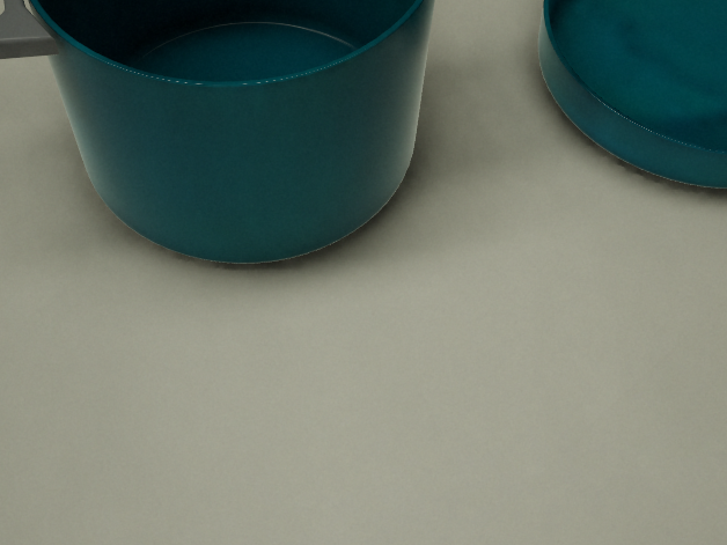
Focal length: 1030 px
- Between the spot at pixel <682, 225> and the spot at pixel <556, 516>, which is nearer the lens?
[a] the spot at pixel <682, 225>
[b] the spot at pixel <556, 516>
- b
- Between the spot at pixel <213, 361> and the spot at pixel <53, 116>, which is nearer the lens?
[a] the spot at pixel <53, 116>
[b] the spot at pixel <213, 361>
- b
- Where along the depth axis is the spot at pixel <371, 351>, counting from the camera?
[a] 6.7 cm
[b] 3.2 cm
[c] 29.5 cm
[d] 14.1 cm
- c
- How far into the scene is the spot at pixel <58, 57>, counting from the camera?
[a] 26.5 cm
[b] 7.1 cm
[c] 13.7 cm
[d] 3.7 cm
- a
- I need to know: is the spot at pixel <63, 444> over 20 cm from the camera?
[a] Yes
[b] No
- a
- In the actual world, the spot at pixel <63, 444> is how far from the spot at pixel <53, 116>?
[a] 12.0 cm
[b] 26.4 cm
- a
